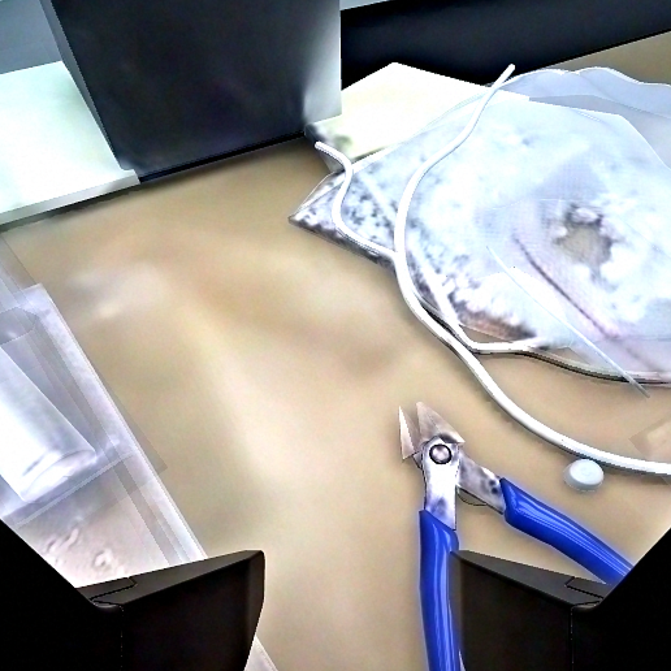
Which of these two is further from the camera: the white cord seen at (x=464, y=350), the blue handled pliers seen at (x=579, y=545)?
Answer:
The white cord
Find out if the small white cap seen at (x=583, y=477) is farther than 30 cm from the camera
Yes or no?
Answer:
No
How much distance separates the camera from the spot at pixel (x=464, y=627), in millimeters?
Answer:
80 mm
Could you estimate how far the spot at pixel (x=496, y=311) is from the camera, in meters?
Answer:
0.255 m
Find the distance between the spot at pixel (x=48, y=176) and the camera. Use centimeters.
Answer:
33.8 cm
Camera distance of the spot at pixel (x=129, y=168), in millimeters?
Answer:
342 mm
